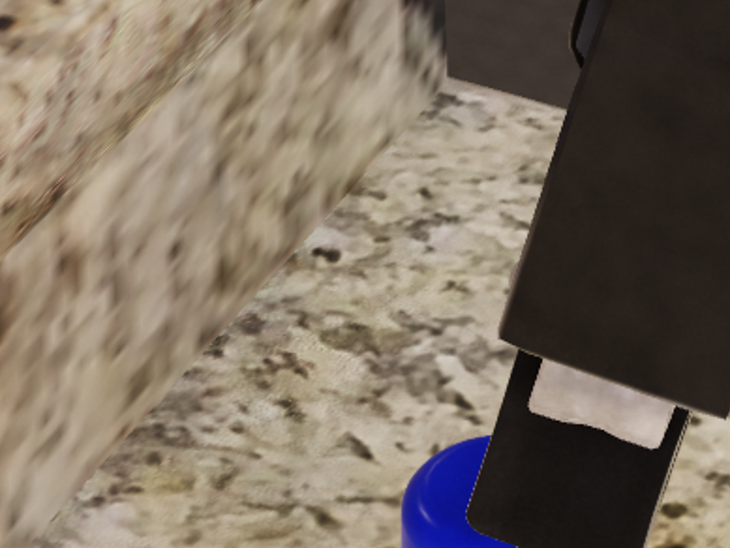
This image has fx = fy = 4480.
Quick one: depth of the surface at (676, 417) (cm)? No need to be exact. Number only.
52
Depth to the surface at (254, 355), please. Use cm. No need to be exact. Number only.
93
Find the distance between the surface at (177, 443) and the camera. Use cm. No need to be exact. Number only.
90
Looking at this photo, what's the depth of the surface at (393, 237) (cm)? No need to be exact. Number only.
96
How far away from the viewer does the surface at (537, 182) sit (cm)? No need to be exact. Number only.
98
Straight-line distance, the surface at (254, 355) to the surface at (468, 222) (cm)? No need to be exact. Number only.
7
Less than 50 cm between the lens and the surface at (468, 222)? Reply YES or NO.
NO.
dist the surface at (676, 417) to the surface at (177, 443) (cm)? No need to be exact. Number only.
39
